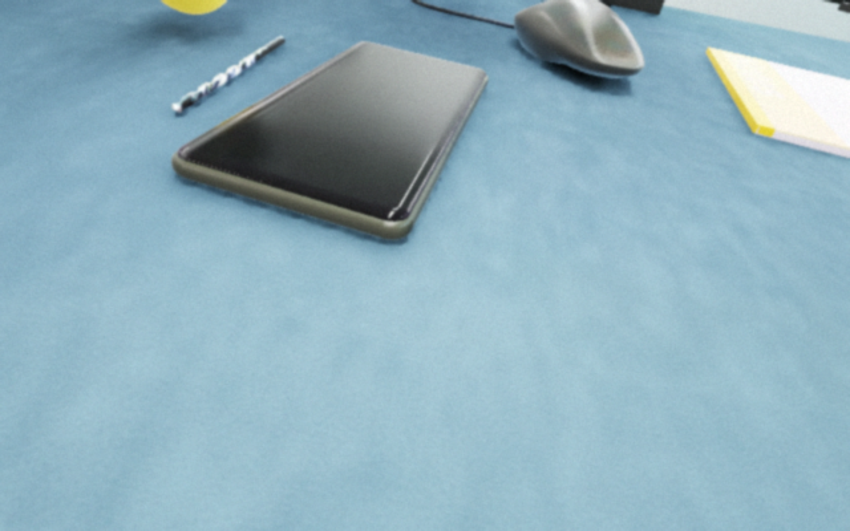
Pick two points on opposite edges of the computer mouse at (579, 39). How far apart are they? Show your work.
Real span ≈ 7.8 cm
Edges: (517, 39), (634, 39)
Apparent span = 634 - 517 = 117 px
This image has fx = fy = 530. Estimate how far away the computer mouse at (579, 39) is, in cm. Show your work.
Distance = focal length × real span / apparent span = 530 × 7.8 / 117 = 35.3 cm
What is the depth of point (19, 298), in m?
0.115
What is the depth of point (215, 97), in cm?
21.8
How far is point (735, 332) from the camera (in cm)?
14.7
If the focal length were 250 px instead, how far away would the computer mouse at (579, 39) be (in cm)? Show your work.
Distance = focal length × real span / apparent span = 250 × 7.8 / 117 = 16.7 cm
